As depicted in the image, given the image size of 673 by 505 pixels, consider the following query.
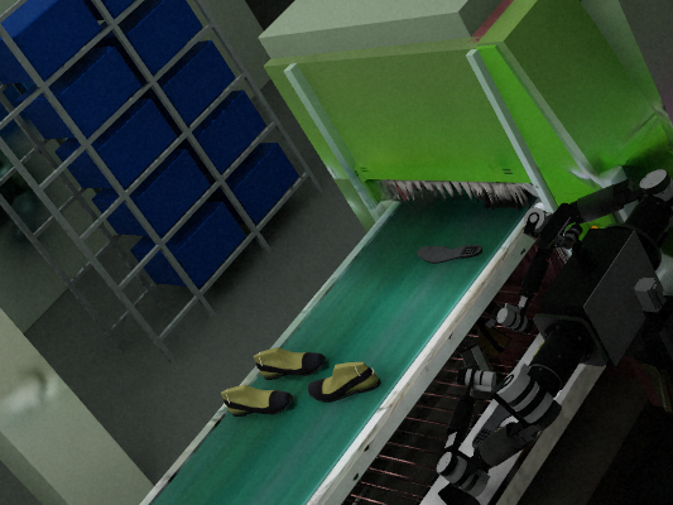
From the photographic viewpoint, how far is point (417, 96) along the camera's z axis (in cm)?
422.5

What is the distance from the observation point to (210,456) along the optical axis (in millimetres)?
4112

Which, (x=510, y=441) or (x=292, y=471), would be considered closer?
(x=510, y=441)

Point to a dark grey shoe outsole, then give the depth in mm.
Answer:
(428, 256), 4366 mm

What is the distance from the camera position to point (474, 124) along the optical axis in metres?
4.143

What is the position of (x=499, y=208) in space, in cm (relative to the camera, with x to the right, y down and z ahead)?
(59.2, -15.8, 439.3)

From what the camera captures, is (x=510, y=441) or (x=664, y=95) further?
(x=664, y=95)

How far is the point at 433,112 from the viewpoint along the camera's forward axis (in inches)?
166.73

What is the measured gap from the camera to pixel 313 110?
4.608 metres

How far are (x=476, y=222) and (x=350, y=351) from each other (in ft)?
2.240

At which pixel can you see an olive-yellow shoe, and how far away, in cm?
(234, 398), 416.1 cm

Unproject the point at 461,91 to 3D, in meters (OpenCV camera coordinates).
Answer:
(0.420, -0.540, 4.058)

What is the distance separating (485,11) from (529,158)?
50.8 cm

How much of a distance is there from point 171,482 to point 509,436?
1.245 meters

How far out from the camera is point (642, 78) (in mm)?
4078

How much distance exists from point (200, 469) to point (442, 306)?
38.75 inches

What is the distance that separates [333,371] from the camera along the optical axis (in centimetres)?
394.8

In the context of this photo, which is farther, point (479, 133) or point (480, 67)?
point (479, 133)

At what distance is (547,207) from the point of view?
416.5cm
